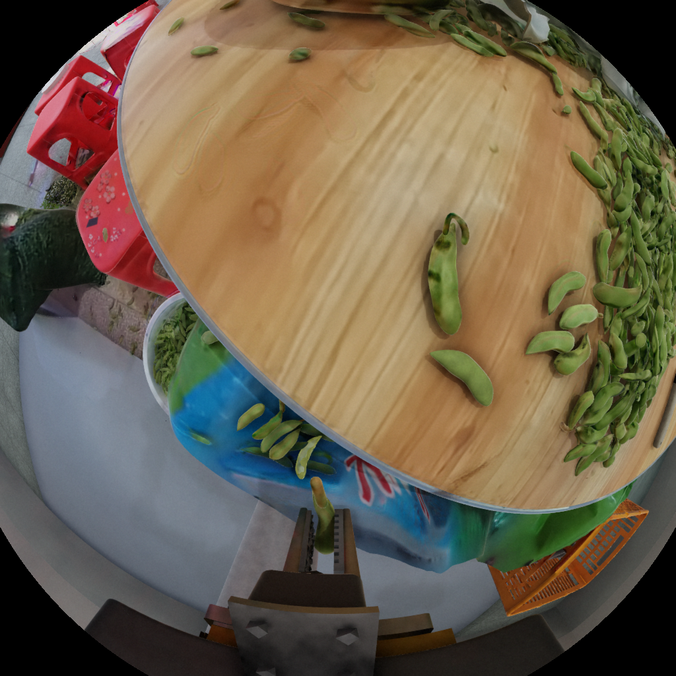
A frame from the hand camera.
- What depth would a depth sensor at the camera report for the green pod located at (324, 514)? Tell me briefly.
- Roughly 10.5 cm.
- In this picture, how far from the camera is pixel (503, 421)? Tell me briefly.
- It's 13.3 cm away.
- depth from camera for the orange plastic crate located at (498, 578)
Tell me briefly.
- 37.7 cm, roughly.
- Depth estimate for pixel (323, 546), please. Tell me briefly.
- About 10.6 cm.
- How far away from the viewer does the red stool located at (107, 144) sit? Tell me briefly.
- About 63.0 cm.
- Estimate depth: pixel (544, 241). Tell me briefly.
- The depth is 12.1 cm.
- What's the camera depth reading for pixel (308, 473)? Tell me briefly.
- Roughly 24.3 cm from the viewpoint.
